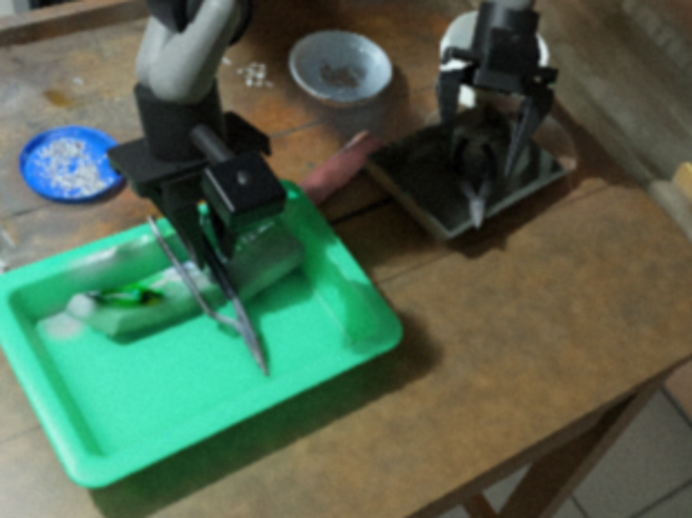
- estimated depth of the long nose pliers near (214, 267) (inches): 28
- Euclidean the white bowl near (305, 47)–the long nose pliers near (214, 267) (inches): 12
- camera range to the white bowl near (305, 47) (inches): 36
- the green tray near (123, 379) depth (from camera) (inches): 27
- depth at the blue lid tray near (34, 174) (inches): 31
- pixel (190, 87) z distance from camera (inches): 24
